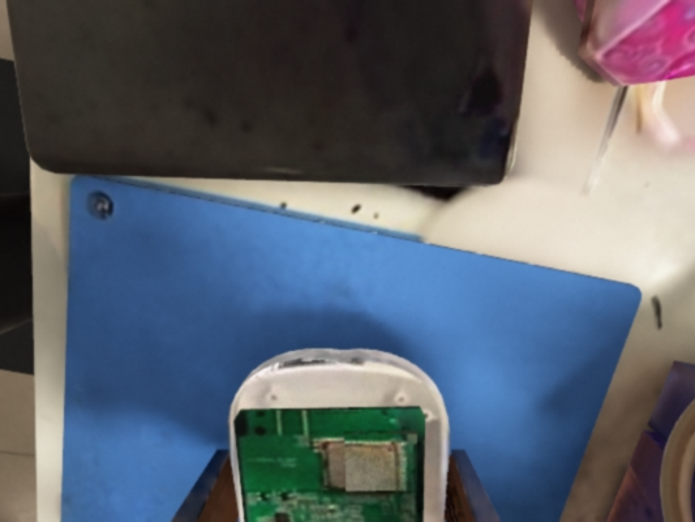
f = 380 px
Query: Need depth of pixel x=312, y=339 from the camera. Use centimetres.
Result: Roughly 13.8 centimetres.
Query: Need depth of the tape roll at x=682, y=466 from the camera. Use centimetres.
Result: Roughly 10.2 centimetres.
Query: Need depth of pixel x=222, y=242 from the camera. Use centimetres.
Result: Roughly 13.2 centimetres.
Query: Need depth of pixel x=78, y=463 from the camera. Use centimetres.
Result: Roughly 15.4 centimetres.
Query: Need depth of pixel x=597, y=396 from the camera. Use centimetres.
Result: Roughly 13.9 centimetres.
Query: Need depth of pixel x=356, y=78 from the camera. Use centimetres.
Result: Roughly 11.3 centimetres.
